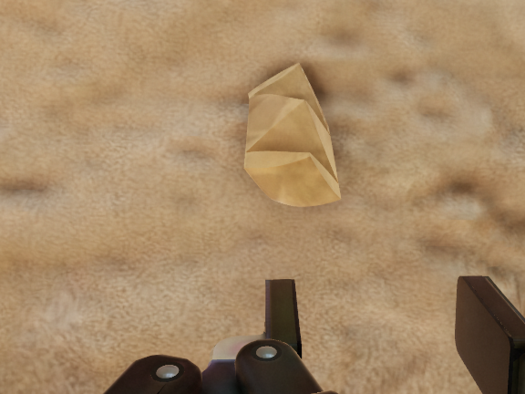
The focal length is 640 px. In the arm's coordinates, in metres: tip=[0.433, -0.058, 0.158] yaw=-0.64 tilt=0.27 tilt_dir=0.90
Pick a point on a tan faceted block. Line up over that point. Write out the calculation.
Tan faceted block: pixel (307, 164)
Going straight down, the gripper lands at: (337, 271)
Error right in the picture ≈ -0.016 m
Error up in the picture ≈ 0.040 m
Picture right, in the arm's axes = (cos(yaw), sin(yaw)) = (cos(-0.64), sin(-0.64)) = (0.802, -0.597)
Picture up, in the arm's axes = (-sin(yaw), cos(yaw)) = (0.597, 0.802)
Move = error right * picture right + error up * picture up = -0.016 * (0.802, -0.597) + 0.040 * (0.597, 0.802) = (0.011, 0.042) m
Goal = tip + move = (0.433, -0.058) + (0.011, 0.042) = (0.444, -0.016) m
Length of the move = sqrt(0.011^2 + 0.042^2) = 0.043 m
Lined up before moving (within 0.02 m)? 0.043 >= 0.02, so no
